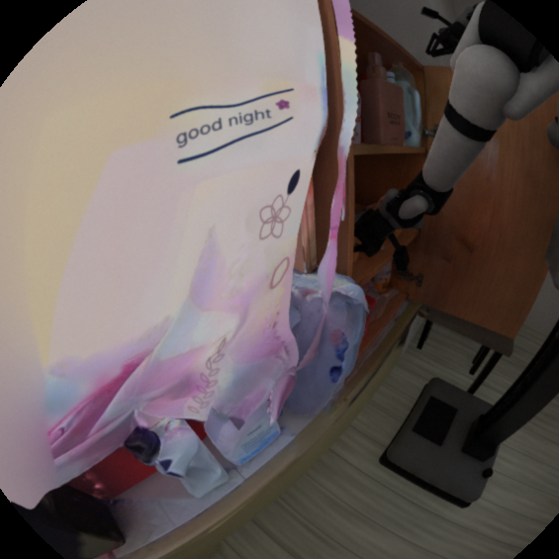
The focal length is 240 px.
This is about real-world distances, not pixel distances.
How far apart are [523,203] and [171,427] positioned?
1.01 metres

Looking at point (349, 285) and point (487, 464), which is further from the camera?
point (487, 464)

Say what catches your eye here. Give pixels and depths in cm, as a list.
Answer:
- dusty pink pump bottle (375,96): 36.7 cm

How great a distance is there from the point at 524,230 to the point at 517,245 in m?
0.06

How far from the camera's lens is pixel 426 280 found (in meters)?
0.78

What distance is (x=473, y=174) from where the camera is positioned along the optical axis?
50.6 centimetres

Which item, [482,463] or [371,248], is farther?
[482,463]

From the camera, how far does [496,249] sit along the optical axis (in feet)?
1.79

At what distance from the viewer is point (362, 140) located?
551 mm

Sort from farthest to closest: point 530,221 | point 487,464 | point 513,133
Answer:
1. point 487,464
2. point 530,221
3. point 513,133

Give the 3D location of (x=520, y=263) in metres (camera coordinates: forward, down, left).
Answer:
(0.491, -0.060, -0.759)

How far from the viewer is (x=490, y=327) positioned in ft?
2.12

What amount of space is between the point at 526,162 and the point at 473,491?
3.630 ft

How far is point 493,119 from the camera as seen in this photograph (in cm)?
12.9

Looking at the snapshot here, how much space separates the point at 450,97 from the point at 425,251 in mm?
682

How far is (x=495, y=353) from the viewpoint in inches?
27.02

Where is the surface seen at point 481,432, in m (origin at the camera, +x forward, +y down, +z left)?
(0.522, 0.544, -0.719)

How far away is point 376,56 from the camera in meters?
0.33
